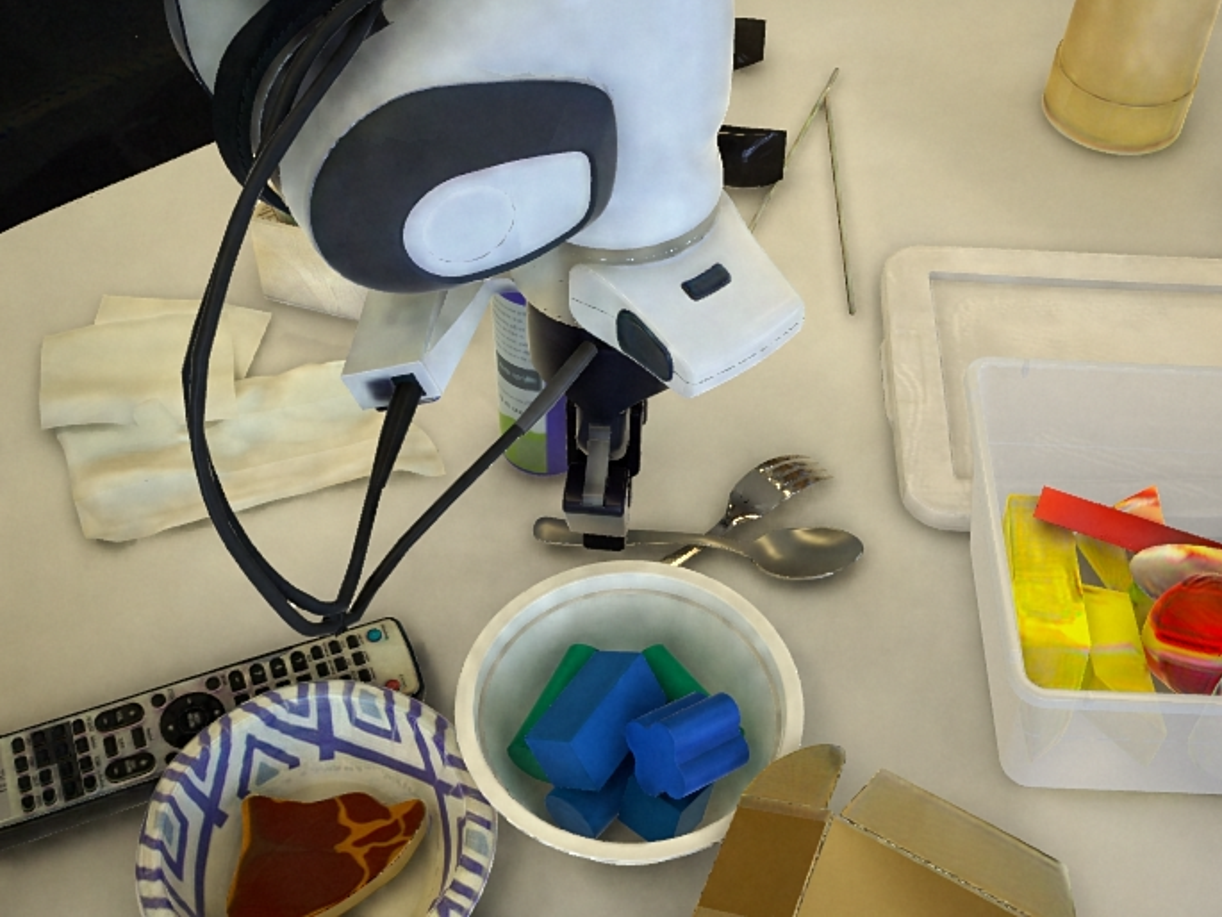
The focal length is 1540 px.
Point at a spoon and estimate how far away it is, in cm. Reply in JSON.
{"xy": [814, 545], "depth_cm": 82.1}
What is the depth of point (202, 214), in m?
0.989
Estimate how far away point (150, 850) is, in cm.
65.2
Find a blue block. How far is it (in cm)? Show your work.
Position in the image: (607, 696)
Edge pixels: (549, 779), (645, 659)
Span in the image = sqrt((645 - 549)**2 + (779 - 659)**2) = 154 px
Physical span ~ 6.8 cm
Distance from the camera = focal length * physical span / span in the image = 1540 * 6.8 / 154 = 68.0 cm
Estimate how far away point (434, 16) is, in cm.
51.0
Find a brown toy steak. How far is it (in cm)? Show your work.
Position in the image: (275, 867)
Edge pixels: (241, 854), (413, 854)
Span in the image = 413 - 241 = 172 px
Physical span ~ 7.4 cm
Distance from the camera = focal length * physical span / span in the image = 1540 * 7.4 / 172 = 66.3 cm
